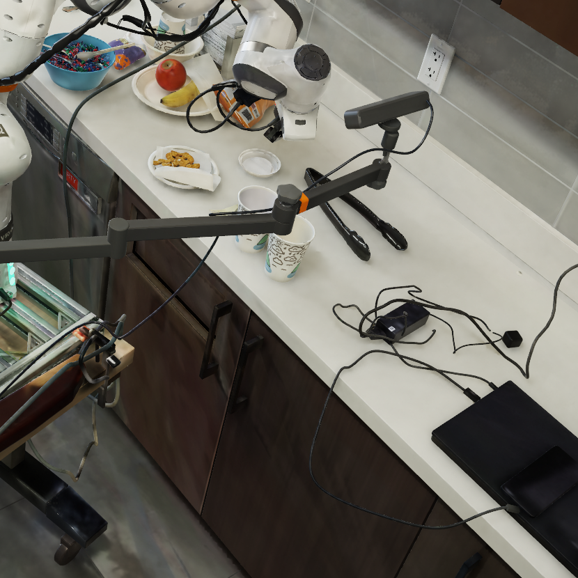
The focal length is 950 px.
Compute the norm of the vector from the laptop @ [476, 448] to the yellow banana @ [181, 99]. Give it in metres. Roughly 1.1 metres
Estimate how far from the lens the blue bowl @ [73, 81] is. Give it in metres. Roughly 2.1 metres
Camera distance of the spot at pixel [93, 162], in metres? Roughly 2.1 metres
distance the spot at pixel [264, 512] and the spot at pixel [434, 242]
Give it in metres. Roughly 0.7 metres
How much more remote from the camera is the yellow banana @ [181, 99] than the flat black box @ [552, 485], in metres? Roughly 0.6 metres
Give me the range from the camera to the laptop @ [476, 448]. Give it in metres. Roughly 1.6 metres
Let me know the depth of the spot at pixel [434, 242]. Give it in metres. Roughly 2.0 metres
